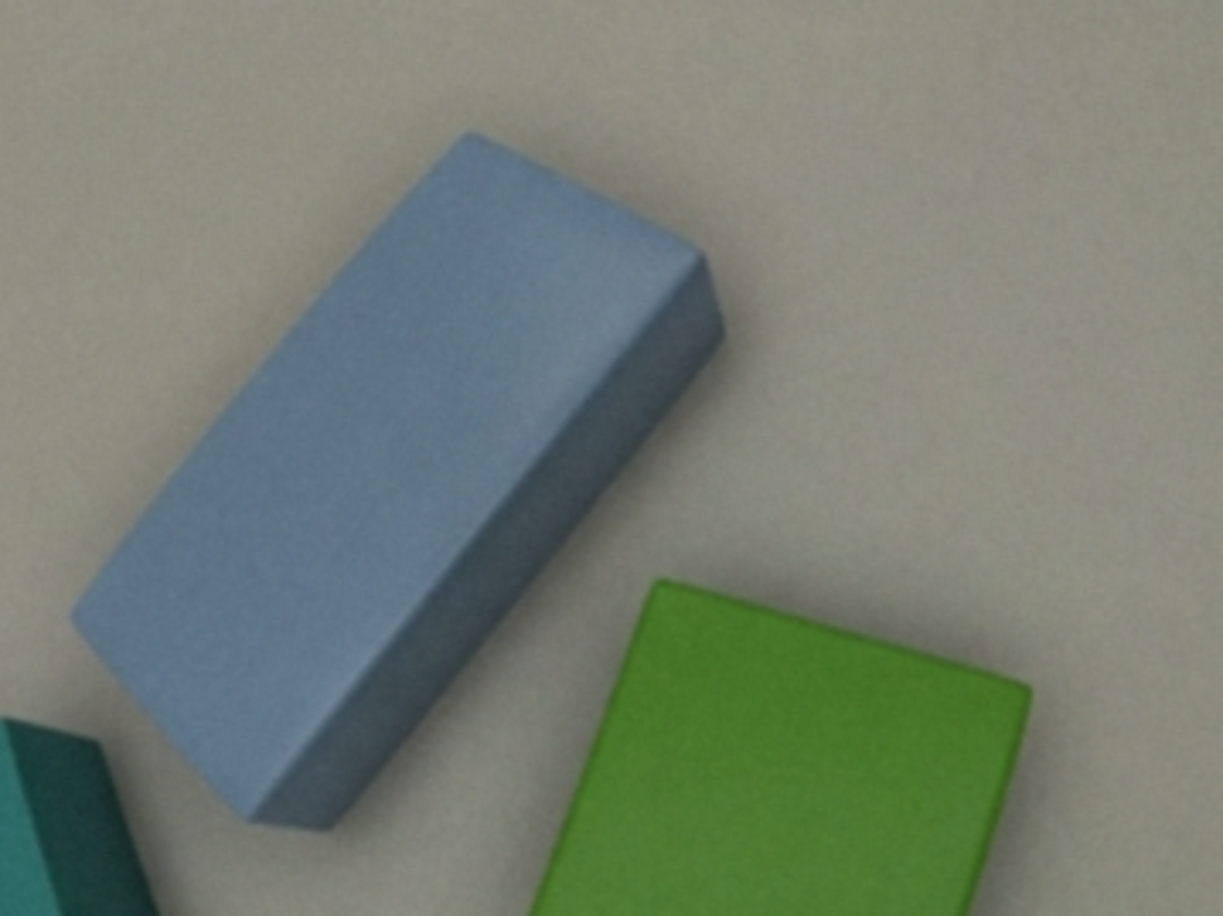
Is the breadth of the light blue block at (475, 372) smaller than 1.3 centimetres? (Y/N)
N
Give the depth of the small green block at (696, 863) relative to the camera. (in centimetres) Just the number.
6.7
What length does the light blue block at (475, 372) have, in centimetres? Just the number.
5.7
